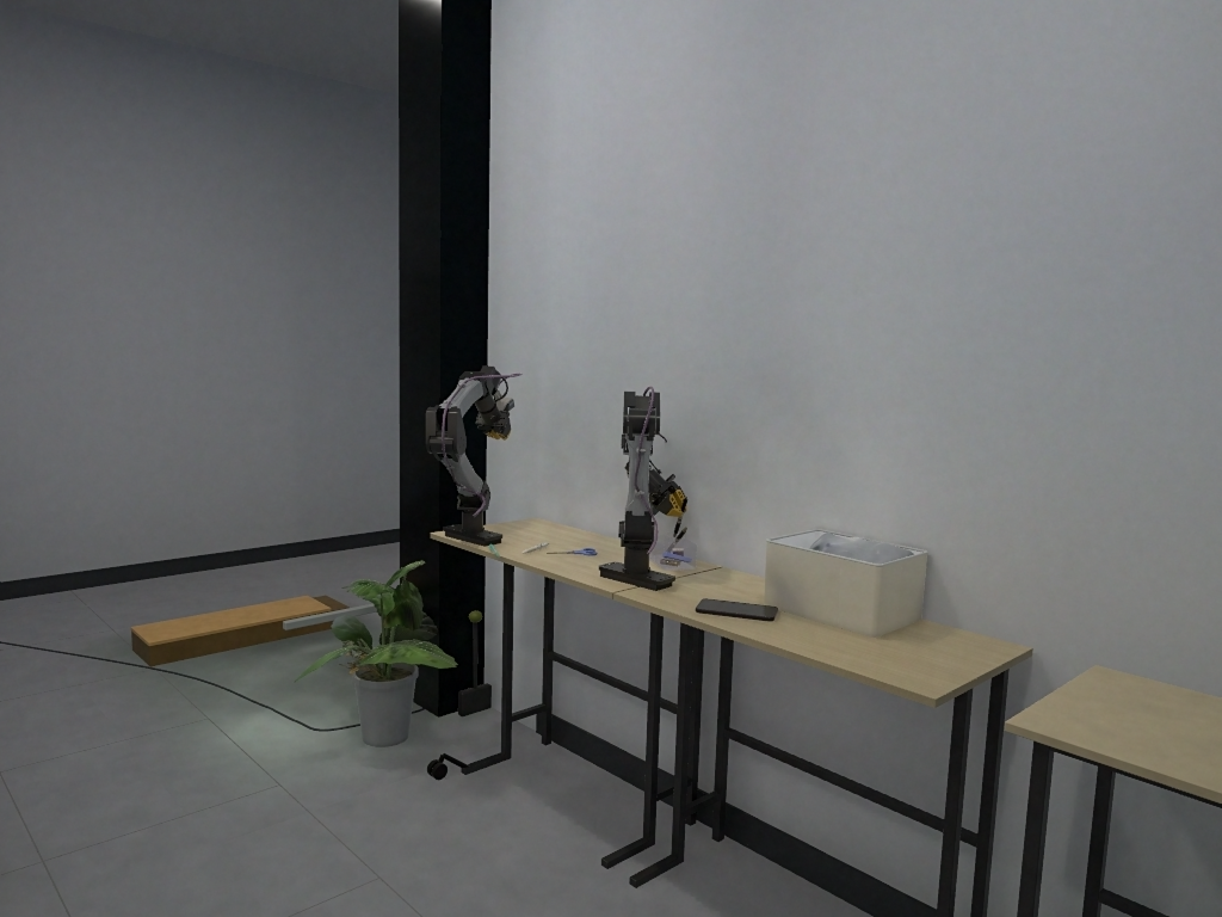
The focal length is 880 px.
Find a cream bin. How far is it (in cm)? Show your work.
Location: (895, 594)
Edge pixels: (766, 567), (923, 598)
Size in the image = sqrt((923 - 766)^2 + (598 - 567)^2) = 160 px
True size ≈ 34.2 cm
Depth = focal length * true size / size in the image = 880 * 34.2 / 160 = 188.1 cm
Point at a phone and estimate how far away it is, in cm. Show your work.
Location: (715, 604)
Edge pixels: (698, 605), (776, 614)
Size in the image = sqrt((776 - 698)^2 + (614 - 605)^2) = 79 px
True size ≈ 17.3 cm
Depth = focal length * true size / size in the image = 880 * 17.3 / 79 = 192.7 cm
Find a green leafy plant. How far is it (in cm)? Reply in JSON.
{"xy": [377, 688], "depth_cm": 281.2}
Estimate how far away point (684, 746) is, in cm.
222.8
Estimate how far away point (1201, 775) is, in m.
1.249
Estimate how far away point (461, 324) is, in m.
2.988
